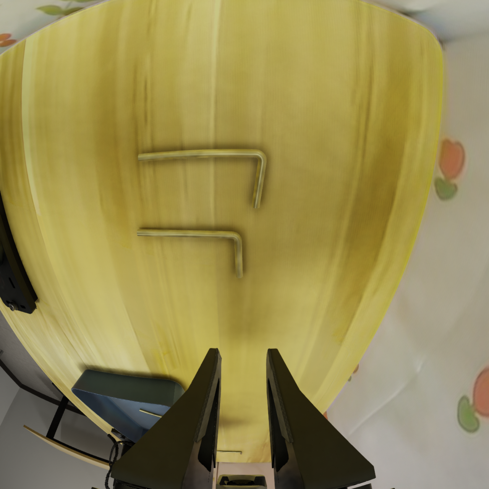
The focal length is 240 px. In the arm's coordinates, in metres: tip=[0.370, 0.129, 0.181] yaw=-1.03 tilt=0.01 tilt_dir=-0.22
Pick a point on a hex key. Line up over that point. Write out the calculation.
Hex key: at (260, 157)
Spot straight below the gripper: (243, 269)
Error right in the image ≈ 0.010 m
Error up in the image ≈ 0.087 m
Image right, in the arm's axes = (cos(yaw), sin(yaw)) = (cos(-1.03), sin(-1.03)) = (0.515, -0.857)
Image up, in the arm's axes = (-sin(yaw), cos(yaw)) = (0.857, 0.515)
Move = error right · image right + error up · image up = 0.010 · (0.515, -0.857) + 0.087 · (0.857, 0.515) = (0.080, 0.036) m
Goal = tip + move = (0.370, 0.129) + (0.080, 0.036) = (0.450, 0.165) m
Length of the move = √(0.080² + 0.036²) = 0.088 m
Lined up already (within 0.02 m)? 0.088 ≥ 0.02, so no
